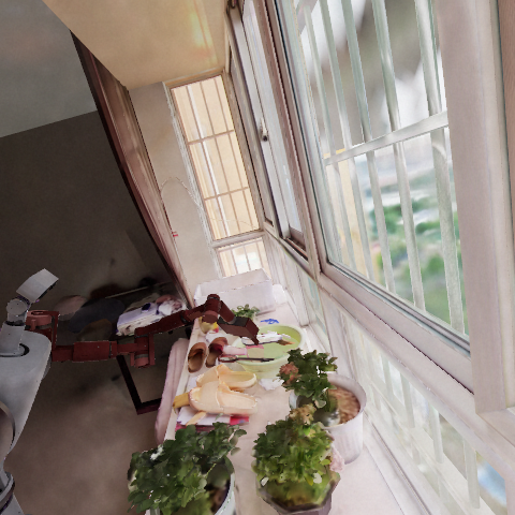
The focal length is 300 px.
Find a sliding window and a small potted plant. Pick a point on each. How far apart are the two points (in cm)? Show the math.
Sliding window: pixel (256, 114), depth ≈ 146.1 cm
Small potted plant: pixel (287, 458), depth ≈ 69.7 cm
Offset in the image plane ≈ 116.2 cm
Depth offset = 146.1 − 69.7 = 76.4 cm
Distance = √(offset in the image plane² + depth offset²) = √(116.2² + 76.4²) = 139.1 cm
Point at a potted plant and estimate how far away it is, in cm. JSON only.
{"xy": [170, 481], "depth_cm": 64.6}
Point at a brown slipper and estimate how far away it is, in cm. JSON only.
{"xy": [197, 361], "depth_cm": 162.2}
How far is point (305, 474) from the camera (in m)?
0.66
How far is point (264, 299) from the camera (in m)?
1.97
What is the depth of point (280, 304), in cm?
208.5
